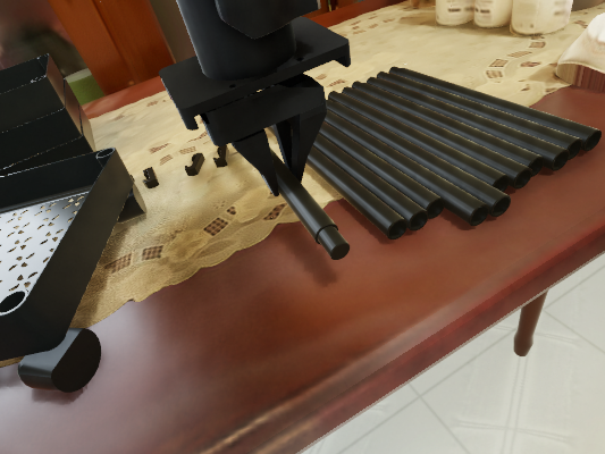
1. Say whether the black tray at (48,334) is located less than 100 mm from the camera that shot this. (Y/N)
N.
2. What's the depth of point (80,177) in this frame? [millimeters]
354 mm.
3. How far does the camera sit from the black leg at (327,227)? [millimeters]
238 mm.
